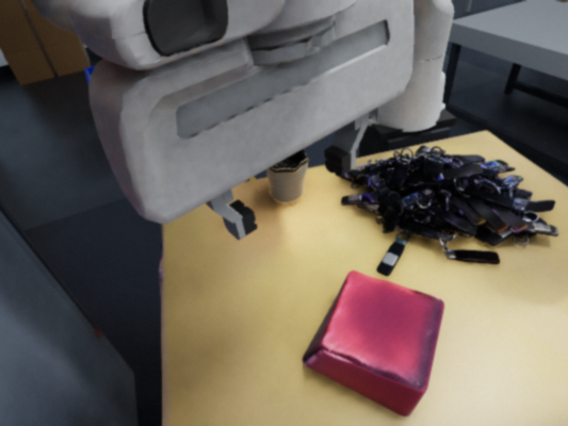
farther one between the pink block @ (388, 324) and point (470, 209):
point (470, 209)
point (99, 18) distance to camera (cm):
11.7
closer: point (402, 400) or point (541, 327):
point (402, 400)
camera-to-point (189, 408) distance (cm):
40.1
